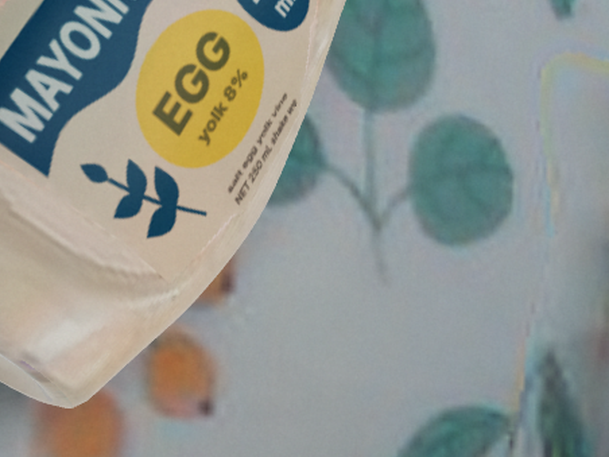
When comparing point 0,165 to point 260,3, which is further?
point 260,3

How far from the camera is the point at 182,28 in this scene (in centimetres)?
20.3

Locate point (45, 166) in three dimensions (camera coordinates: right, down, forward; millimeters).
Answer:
(-41, -10, 188)

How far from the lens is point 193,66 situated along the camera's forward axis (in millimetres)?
203

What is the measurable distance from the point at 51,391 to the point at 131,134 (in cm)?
4.4

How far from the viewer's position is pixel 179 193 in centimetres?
20.1

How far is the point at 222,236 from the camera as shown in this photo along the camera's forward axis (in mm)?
210

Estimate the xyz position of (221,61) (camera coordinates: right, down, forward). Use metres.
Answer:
(-0.014, -0.029, 0.207)

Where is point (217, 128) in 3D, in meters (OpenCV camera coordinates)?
(-0.015, -0.017, 0.206)

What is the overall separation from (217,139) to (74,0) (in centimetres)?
3.4

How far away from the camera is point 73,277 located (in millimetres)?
189

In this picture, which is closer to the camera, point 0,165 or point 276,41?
point 0,165

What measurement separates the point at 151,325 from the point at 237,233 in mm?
24

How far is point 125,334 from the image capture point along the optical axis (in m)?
0.20

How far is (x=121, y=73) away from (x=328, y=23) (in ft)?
0.15

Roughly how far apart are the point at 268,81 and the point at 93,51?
0.112 ft

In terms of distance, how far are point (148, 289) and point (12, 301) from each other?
0.02m

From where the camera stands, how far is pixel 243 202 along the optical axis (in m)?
0.21

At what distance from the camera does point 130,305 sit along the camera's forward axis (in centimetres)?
19.6

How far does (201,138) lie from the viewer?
0.669 ft
